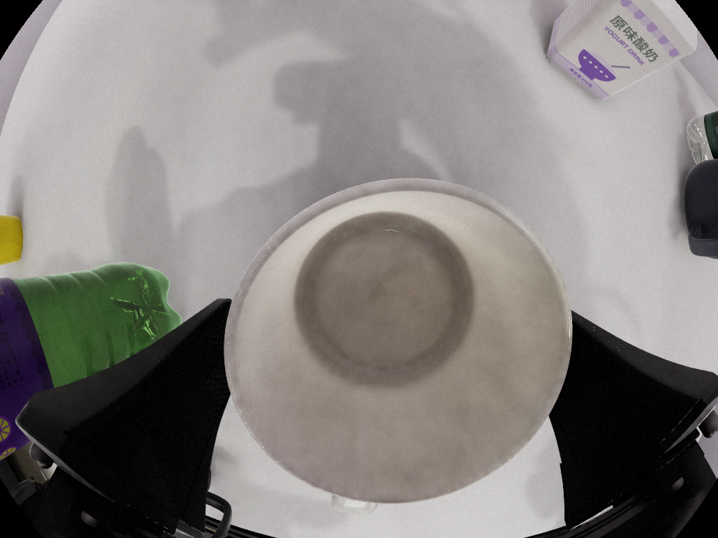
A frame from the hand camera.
What's the camera's distance to the white mug at pixel <400, 401>?
That's 11.8 cm.

Report the point-to-point distance between the white mug at pixel <400, 401> and point <471, 513>.
About 16.4 cm.

At what distance from the camera does point <432, 227> appear?
Maybe 12.9 cm.

Judging from the image, how far is point <578, 351> from point <432, 227>?
I get 8.4 cm.

Estimate how far from the lens point <247, 301> is.
The camera is 5.9 cm from point <247, 301>.

Is point <418, 424> nearer to the camera than point <80, 199>, or the other way round?
Closer: point <418, 424>

